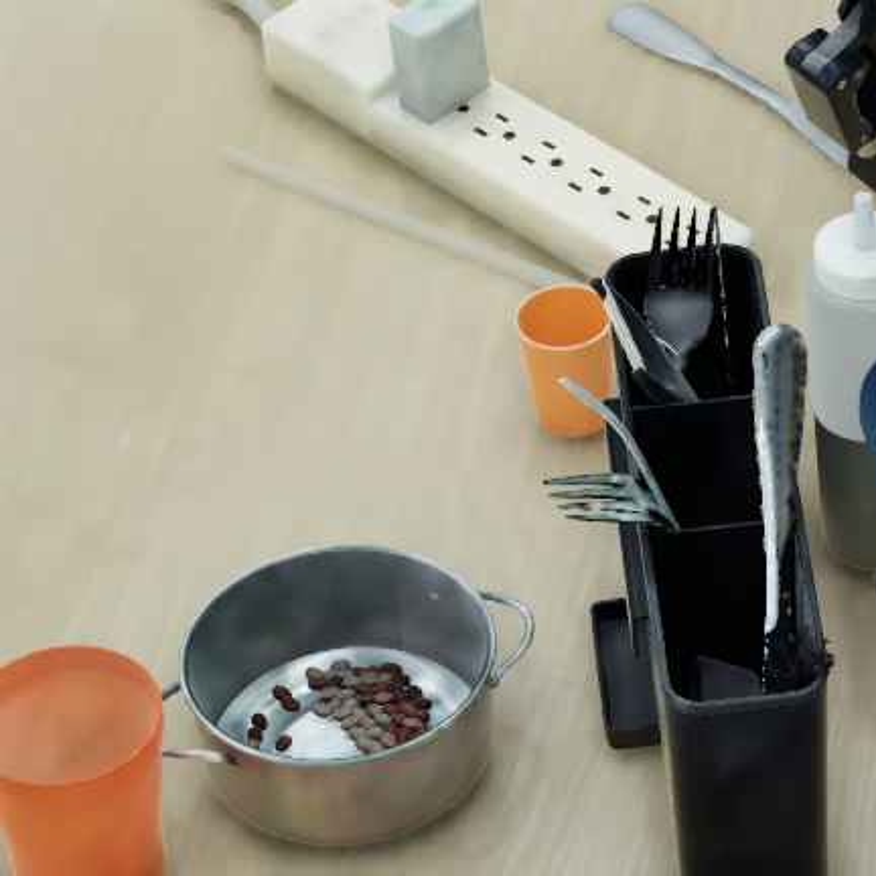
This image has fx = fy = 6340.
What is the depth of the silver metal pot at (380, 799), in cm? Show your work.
Actual size: about 12.6 cm
Opposite edges: (188, 628), (488, 752)
Size in the image = sqrt((488 - 188)^2 + (752 - 628)^2) = 325 px
Depth = focal length * actual size / size in the image = 6340 * 12.6 / 325 = 245.8 cm
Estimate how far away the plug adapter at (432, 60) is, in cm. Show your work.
Actual size: about 4.1 cm
Opposite edges: (393, 66), (486, 54)
Size in the image = sqrt((486 - 393)^2 + (66 - 54)^2) = 94 px
Depth = focal length * actual size / size in the image = 6340 * 4.1 / 94 = 276.5 cm
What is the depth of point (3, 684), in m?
2.391
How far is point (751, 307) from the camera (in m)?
2.514
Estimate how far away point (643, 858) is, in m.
2.412
